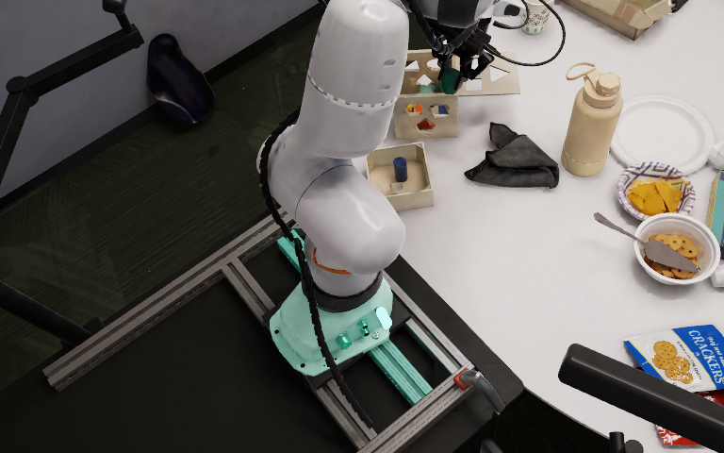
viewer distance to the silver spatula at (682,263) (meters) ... 1.3
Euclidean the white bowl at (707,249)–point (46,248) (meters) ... 2.1
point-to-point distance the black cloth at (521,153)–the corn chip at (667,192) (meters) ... 0.3
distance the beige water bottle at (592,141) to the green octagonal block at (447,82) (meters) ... 0.3
